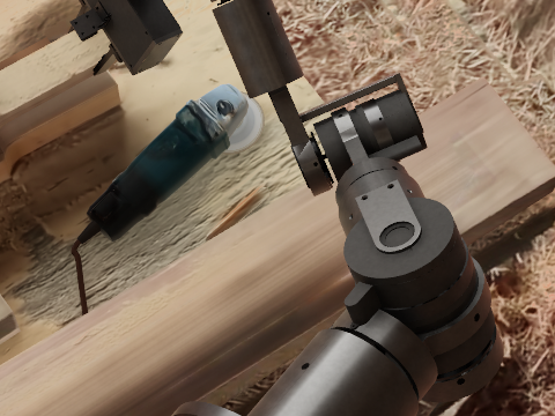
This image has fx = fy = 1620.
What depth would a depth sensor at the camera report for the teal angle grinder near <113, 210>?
Depth: 209 cm.
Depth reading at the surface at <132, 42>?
Roughly 197 cm.
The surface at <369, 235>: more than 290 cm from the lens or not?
nope
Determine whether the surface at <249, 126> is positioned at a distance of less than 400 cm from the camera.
yep
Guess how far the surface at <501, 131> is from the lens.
The surface at <501, 131> sits about 215 cm away.
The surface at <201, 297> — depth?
It's about 203 cm away.
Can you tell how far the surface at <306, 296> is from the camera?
The surface at <306, 296> sits about 204 cm away.
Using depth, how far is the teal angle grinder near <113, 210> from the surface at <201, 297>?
Close to 17 cm.
